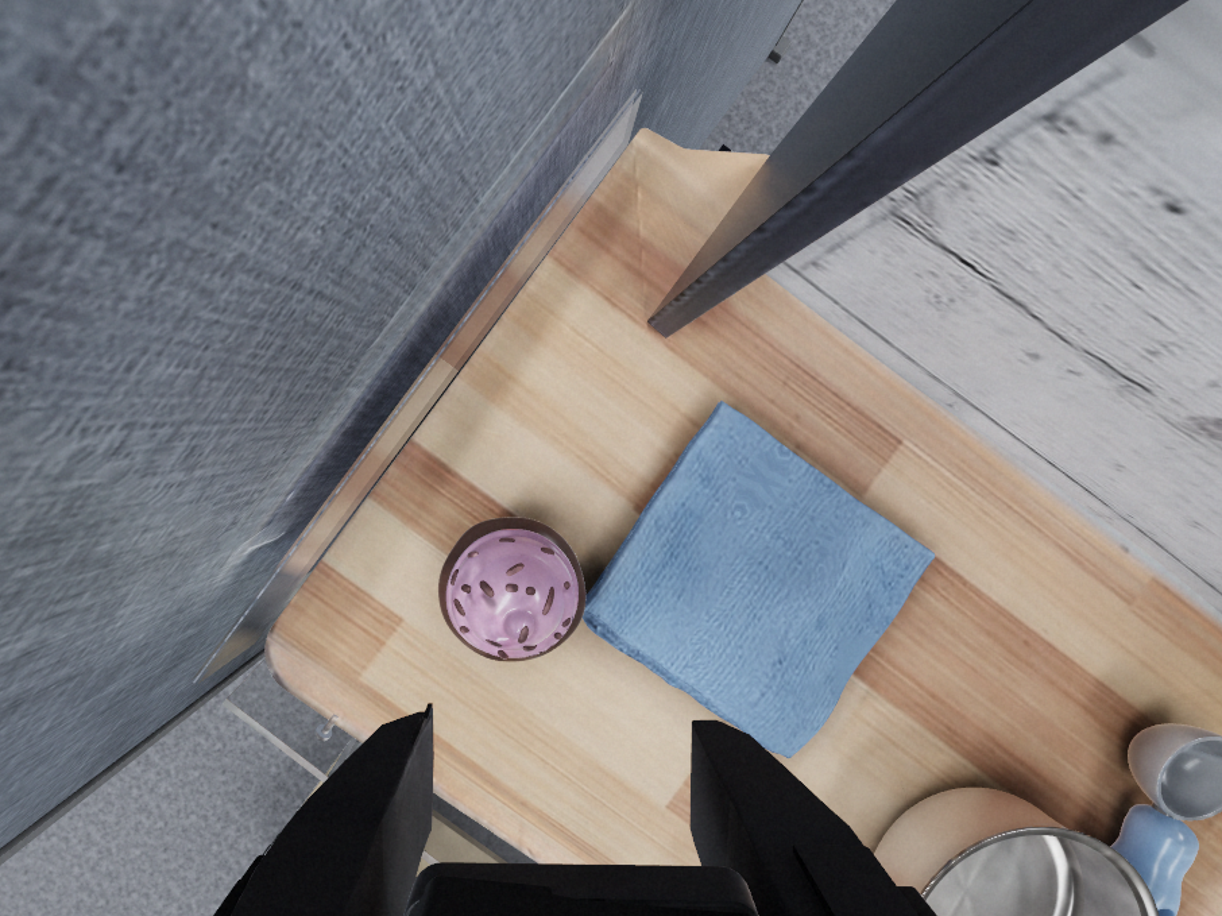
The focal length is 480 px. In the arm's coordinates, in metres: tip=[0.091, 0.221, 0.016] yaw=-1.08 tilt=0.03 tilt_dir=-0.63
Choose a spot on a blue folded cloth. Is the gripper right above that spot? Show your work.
Blue folded cloth: at (822, 569)
Where the gripper would land: (557, 640)
Offset right in the image ≈ 0.106 m
Offset up in the image ≈ 0.016 m
Image right, in the arm's axes = (cos(yaw), sin(yaw)) = (cos(-1.08), sin(-1.08)) = (0.471, -0.882)
Image up, in the arm's axes = (-sin(yaw), cos(yaw)) = (0.882, 0.471)
Move = offset right × image right + offset up × image up = 0.106 × (0.471, -0.882) + 0.016 × (0.882, 0.471) = (0.064, -0.086) m
New position = tip + move = (0.091, 0.221) + (0.064, -0.086) = (0.155, 0.135) m
Distance to move = √(0.064² + (-0.086)²) = 0.107 m
Lined up (within 0.02 m)? 0.107 ≥ 0.02, so no
